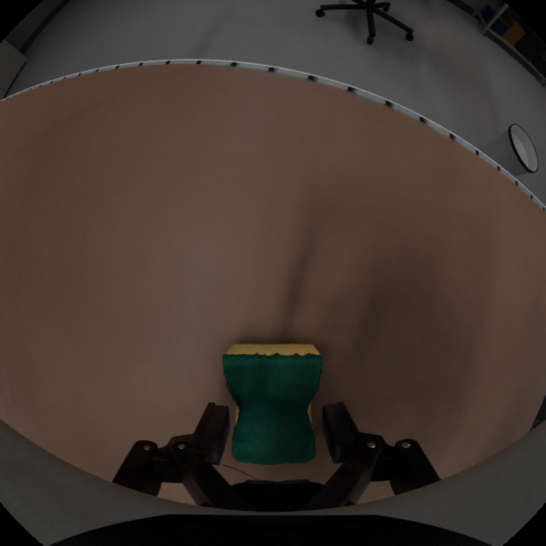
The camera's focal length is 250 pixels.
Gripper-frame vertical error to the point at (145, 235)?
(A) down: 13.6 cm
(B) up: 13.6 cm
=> (B) up: 13.6 cm
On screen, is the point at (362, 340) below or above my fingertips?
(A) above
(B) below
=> (A) above
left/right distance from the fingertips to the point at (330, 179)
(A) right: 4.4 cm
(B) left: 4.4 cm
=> (A) right: 4.4 cm
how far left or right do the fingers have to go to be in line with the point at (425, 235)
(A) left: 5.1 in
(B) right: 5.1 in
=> (B) right: 5.1 in
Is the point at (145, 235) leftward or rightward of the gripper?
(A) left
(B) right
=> (A) left
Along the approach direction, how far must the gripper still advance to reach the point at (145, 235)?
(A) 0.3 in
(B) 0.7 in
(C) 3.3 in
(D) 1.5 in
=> (B) 0.7 in
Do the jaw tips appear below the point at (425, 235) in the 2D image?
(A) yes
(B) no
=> (A) yes
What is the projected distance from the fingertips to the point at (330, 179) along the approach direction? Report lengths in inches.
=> 0.7 in
